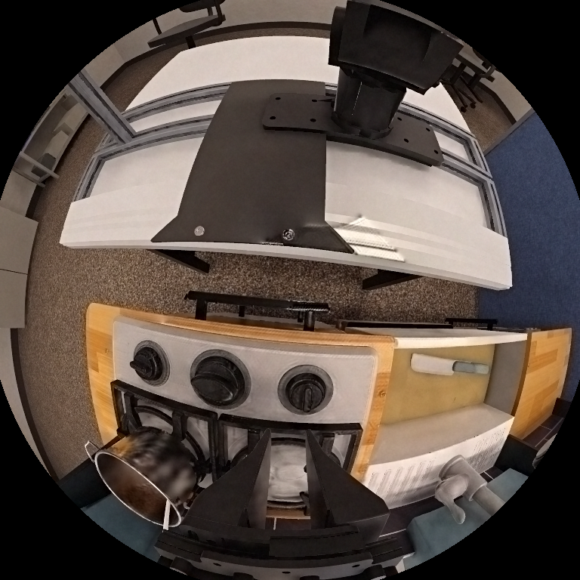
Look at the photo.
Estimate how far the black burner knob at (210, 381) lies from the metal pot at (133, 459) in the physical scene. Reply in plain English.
Straight line: 9.9cm.
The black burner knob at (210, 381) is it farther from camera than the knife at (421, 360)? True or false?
False.
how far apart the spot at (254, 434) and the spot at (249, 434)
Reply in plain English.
It comes to 0.4cm.
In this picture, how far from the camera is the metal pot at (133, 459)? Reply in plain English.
8.9cm or so.
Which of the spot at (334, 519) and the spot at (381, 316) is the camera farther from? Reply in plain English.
The farther one is the spot at (381, 316).
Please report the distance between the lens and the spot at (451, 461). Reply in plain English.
Depth: 16.2cm.
